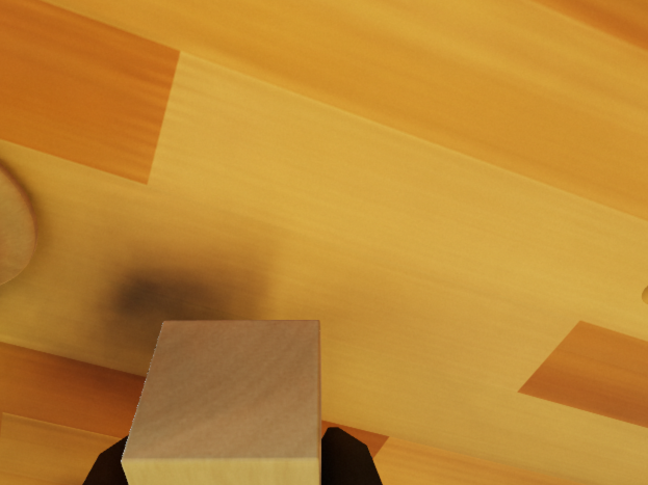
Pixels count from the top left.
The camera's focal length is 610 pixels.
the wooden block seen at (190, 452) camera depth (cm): 8.8
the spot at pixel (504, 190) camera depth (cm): 12.8
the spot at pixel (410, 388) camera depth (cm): 16.6
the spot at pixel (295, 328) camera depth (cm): 10.8
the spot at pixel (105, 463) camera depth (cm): 10.4
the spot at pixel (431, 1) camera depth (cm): 10.6
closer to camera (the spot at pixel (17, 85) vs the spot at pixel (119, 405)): spot at pixel (17, 85)
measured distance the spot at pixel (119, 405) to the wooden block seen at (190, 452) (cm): 9.2
